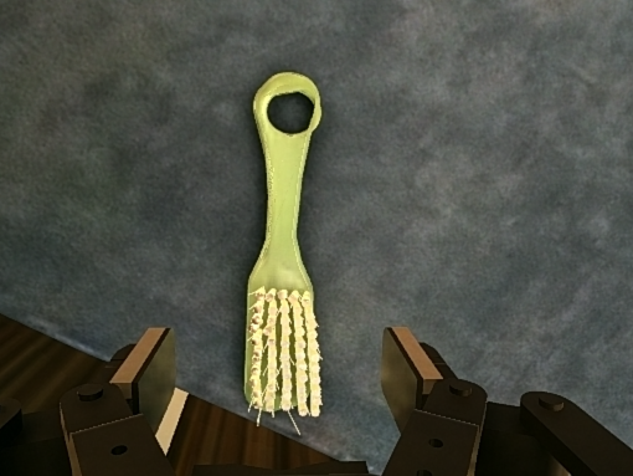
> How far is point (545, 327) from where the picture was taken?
~24.6 cm
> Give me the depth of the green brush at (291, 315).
~22.8 cm
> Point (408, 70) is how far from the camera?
~21.6 cm
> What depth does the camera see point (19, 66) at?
~20.4 cm
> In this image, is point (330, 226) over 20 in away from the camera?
no
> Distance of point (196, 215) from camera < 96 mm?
no
